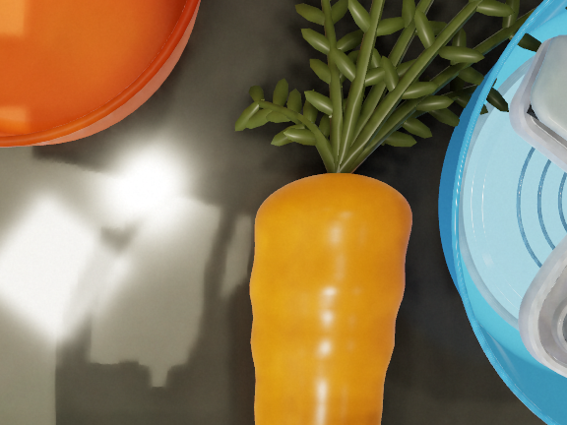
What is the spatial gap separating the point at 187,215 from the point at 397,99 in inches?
2.38

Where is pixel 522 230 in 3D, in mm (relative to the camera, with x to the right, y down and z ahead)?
(63, 5, 217)

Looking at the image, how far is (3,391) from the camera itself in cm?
20.5

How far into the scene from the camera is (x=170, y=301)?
209 mm

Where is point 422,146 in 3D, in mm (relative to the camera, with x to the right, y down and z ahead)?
(36, -17, 215)

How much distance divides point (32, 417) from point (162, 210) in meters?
0.068

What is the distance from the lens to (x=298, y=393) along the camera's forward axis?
172mm

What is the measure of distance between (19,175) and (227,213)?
5.5 cm

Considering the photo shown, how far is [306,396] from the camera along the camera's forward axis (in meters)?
0.171

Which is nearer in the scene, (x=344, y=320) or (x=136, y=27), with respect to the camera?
(x=344, y=320)

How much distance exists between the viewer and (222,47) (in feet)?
0.679

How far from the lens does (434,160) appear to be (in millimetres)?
216

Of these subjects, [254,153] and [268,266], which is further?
[254,153]

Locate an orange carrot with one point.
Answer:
(323,245)

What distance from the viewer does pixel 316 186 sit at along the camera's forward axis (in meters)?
0.179

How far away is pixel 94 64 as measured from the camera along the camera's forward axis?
0.200m

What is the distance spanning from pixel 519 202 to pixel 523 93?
0.034m
